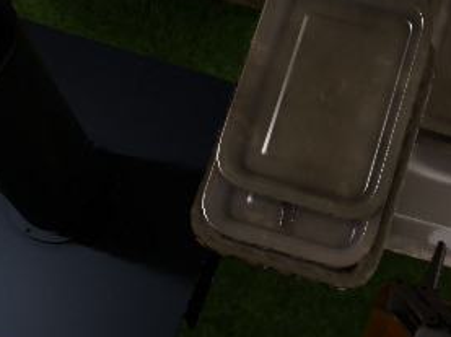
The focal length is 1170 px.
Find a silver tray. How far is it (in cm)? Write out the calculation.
Location: (287, 105)
Edge pixels: (242, 67), (409, 114)
Span in pixels = √((409 - 242)² + (114 - 67)²) = 173 px
Real span ≈ 18.6 cm
Depth = focal length × real span / span in pixels = 1170 × 18.6 / 173 = 125.8 cm
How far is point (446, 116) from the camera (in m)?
1.455
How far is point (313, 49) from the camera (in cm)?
127.8
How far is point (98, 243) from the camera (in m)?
1.870
